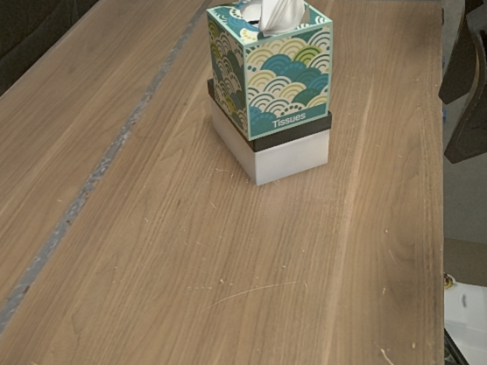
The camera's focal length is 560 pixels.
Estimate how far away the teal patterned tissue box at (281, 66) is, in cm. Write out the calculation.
Actual span ≈ 15.6 cm
Edges: (212, 74), (331, 62)
Span in the image = √((331 − 212)² + (74 − 62)²) = 120 px
Depth = focal length × actual span ÷ span in the image = 560 × 15.6 ÷ 120 = 72.8 cm
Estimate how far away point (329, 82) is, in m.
0.698
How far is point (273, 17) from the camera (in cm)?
61.1
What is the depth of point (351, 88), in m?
0.925
